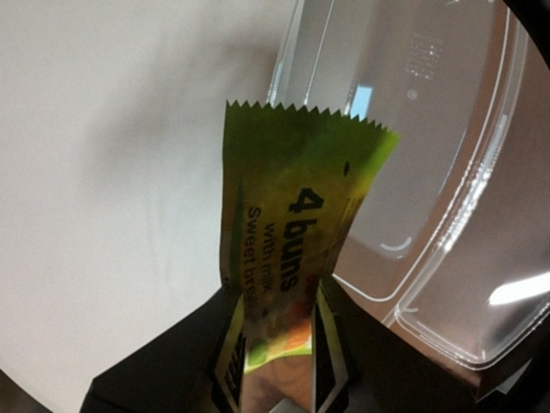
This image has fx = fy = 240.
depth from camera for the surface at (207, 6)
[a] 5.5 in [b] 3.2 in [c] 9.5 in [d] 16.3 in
a
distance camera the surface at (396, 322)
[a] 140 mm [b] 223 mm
b
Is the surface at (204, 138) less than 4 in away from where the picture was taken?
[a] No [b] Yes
a
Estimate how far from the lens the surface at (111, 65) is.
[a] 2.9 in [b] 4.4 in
b
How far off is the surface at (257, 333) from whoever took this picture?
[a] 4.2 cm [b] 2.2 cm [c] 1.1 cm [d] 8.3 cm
d
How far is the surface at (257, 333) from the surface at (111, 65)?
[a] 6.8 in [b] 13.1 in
a
